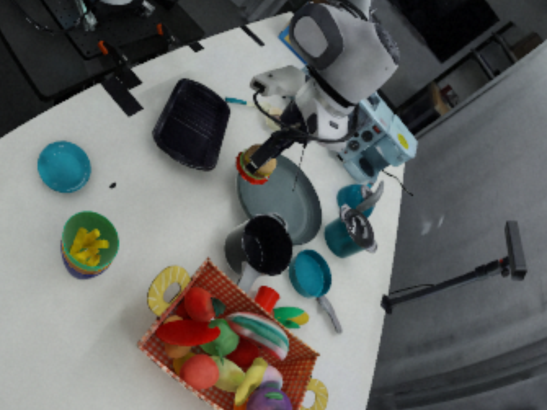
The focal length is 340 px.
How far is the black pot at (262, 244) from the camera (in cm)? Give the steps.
Physical span ≈ 11.1 cm
Opposite edges: (243, 223), (275, 275)
Span in the image = √((275 − 243)² + (275 − 223)²) = 61 px
Depth = focal length × physical span / span in the image = 340 × 11.1 / 61 = 61.9 cm
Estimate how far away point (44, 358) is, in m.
0.293
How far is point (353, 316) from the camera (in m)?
0.763
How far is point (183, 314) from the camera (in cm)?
47.7
